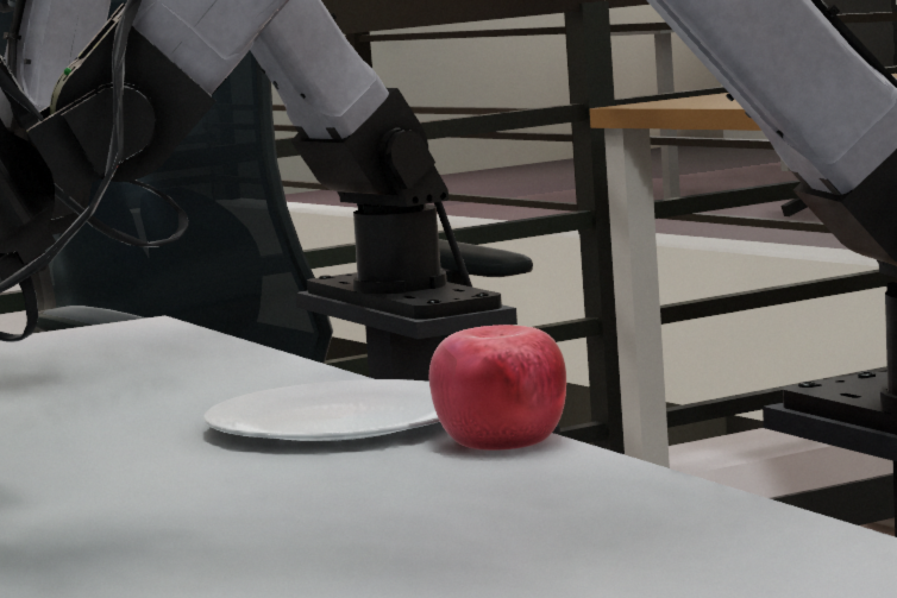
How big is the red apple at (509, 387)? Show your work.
Real span ≈ 7.2 cm
Edges: (429, 387), (565, 387)
Span in the image = 565 - 429 = 136 px
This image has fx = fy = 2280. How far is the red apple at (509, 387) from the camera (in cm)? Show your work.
Distance = focal length · real span / span in the image = 2280 · 7.2 / 136 = 120.7 cm
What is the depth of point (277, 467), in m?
1.209
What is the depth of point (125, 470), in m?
1.231
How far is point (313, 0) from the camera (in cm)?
160.7
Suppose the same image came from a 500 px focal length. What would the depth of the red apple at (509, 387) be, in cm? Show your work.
Distance = focal length · real span / span in the image = 500 · 7.2 / 136 = 26.5 cm
